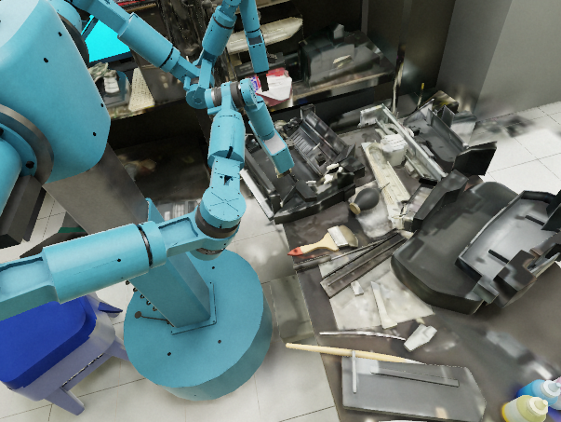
Prompt: between the black printer housing at (430, 278) and the paint brush at (331, 238) which is further from camera
Response: paint brush

Prompt: Quick sanity check: the long wooden stick at (384, 358) more than 20 in out from the camera? Write 1 for yes and 0 for no.
Response: 1

Prompt: How far away does the point at (116, 197) sit from the point where this was shot? Use inches. Number only.
Response: 30

Prompt: I want to know how far the point at (237, 386) is from the camera. Use inches. Number only.
Response: 52

Prompt: Work out how far the point at (375, 300) is from the camera's viewpoint. Use inches. Number only.
Response: 32

Prompt: Does the point at (157, 364) fall at a range of less than 80 in from the camera? Write 1 for yes and 0 for no.
Response: 1

